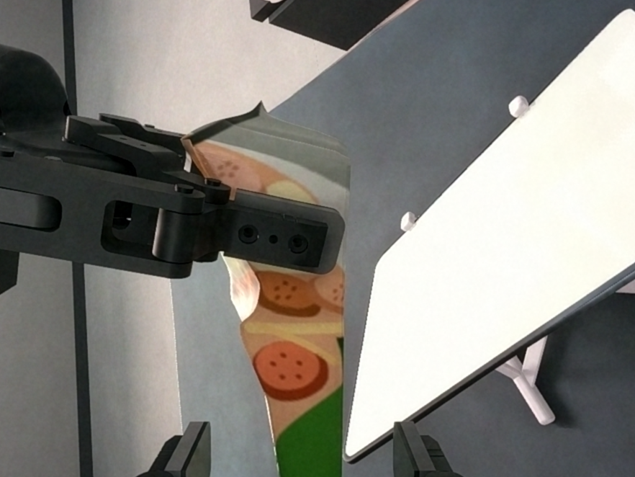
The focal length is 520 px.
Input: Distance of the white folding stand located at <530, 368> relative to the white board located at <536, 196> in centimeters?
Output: They're about 16.8 centimeters apart.
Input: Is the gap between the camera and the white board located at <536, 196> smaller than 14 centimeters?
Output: no
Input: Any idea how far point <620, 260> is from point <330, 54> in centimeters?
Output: I get 165.9 centimeters.
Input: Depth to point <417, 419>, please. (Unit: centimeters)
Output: Depth: 30.6 centimeters.
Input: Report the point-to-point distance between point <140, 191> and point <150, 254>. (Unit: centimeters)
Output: About 2.0 centimeters apart.
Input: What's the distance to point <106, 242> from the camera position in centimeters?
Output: About 14.5 centimeters from the camera.
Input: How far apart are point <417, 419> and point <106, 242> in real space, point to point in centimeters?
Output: approx 22.4 centimeters
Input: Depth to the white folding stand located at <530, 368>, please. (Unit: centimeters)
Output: Somewhere near 42.2 centimeters.
